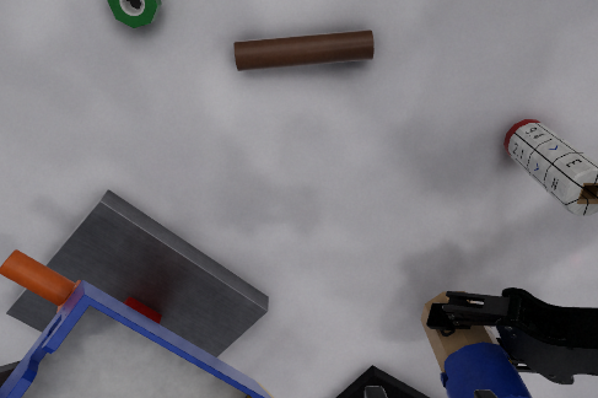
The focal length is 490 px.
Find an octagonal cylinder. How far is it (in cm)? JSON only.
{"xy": [587, 195], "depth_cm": 27.9}
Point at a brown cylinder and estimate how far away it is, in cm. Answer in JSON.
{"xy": [337, 41], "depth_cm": 29.2}
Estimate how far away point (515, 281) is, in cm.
40.6
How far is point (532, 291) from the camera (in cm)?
41.2
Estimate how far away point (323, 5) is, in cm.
29.7
